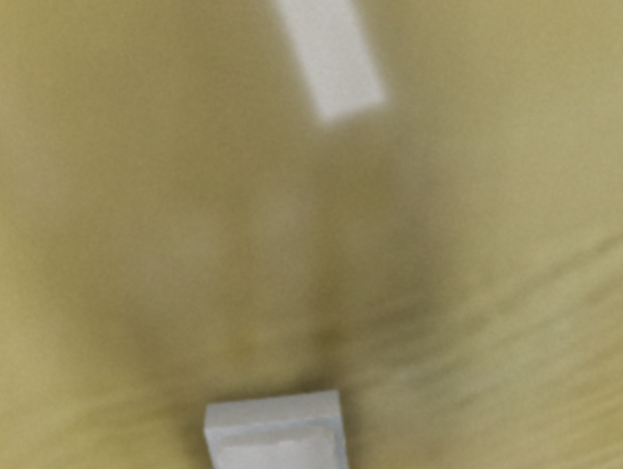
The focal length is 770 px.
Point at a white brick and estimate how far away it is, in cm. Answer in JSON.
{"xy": [304, 446], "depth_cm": 16.6}
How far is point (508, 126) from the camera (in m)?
0.15
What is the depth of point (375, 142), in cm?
15.3
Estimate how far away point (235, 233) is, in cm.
16.1
